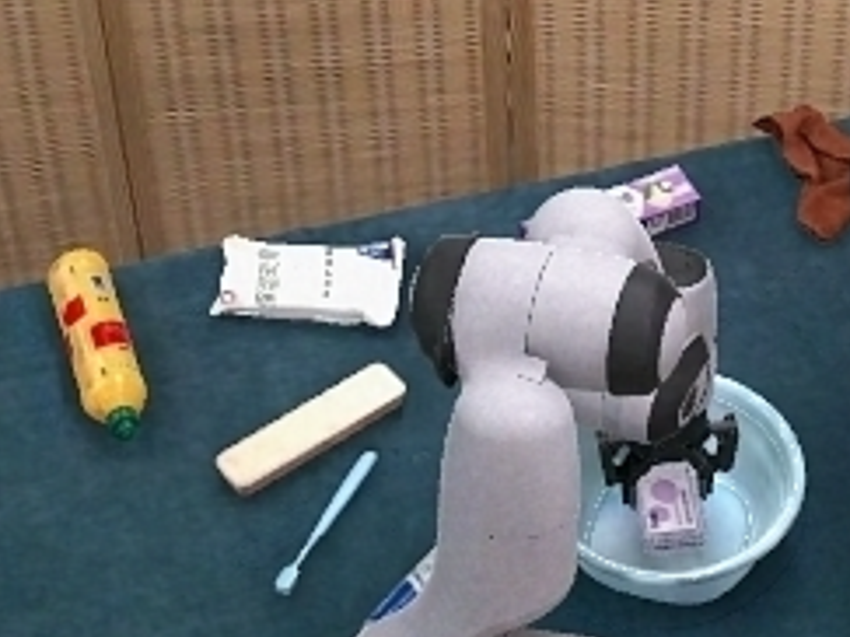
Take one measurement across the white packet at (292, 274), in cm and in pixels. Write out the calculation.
Real span ≈ 18.4 cm
Edges: (224, 269), (398, 284)
Span in pixels = sqrt((398 - 224)^2 + (284 - 269)^2) = 175 px
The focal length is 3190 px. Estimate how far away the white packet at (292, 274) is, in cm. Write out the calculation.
Distance = focal length * real span / span in pixels = 3190 * 18.4 / 175 = 335.4 cm
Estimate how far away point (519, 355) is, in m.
2.467
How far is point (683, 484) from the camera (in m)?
3.139
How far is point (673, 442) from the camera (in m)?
3.028
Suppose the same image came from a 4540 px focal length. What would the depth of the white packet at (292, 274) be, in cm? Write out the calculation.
Distance = focal length * real span / span in pixels = 4540 * 18.4 / 175 = 477.3 cm
